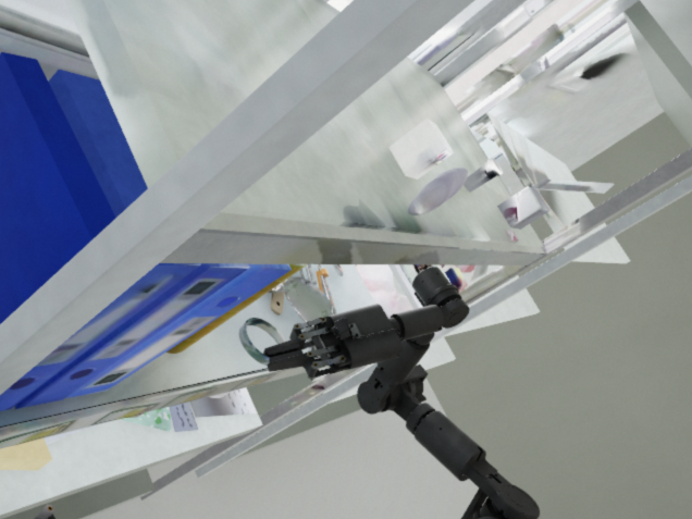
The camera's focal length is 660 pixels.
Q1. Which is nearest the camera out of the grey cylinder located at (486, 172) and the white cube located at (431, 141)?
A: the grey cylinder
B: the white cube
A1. B

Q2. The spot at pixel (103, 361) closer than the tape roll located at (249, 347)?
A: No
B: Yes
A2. B

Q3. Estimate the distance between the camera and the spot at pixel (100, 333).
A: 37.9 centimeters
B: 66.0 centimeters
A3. B

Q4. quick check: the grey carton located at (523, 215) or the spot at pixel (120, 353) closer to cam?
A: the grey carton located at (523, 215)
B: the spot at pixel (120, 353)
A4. B

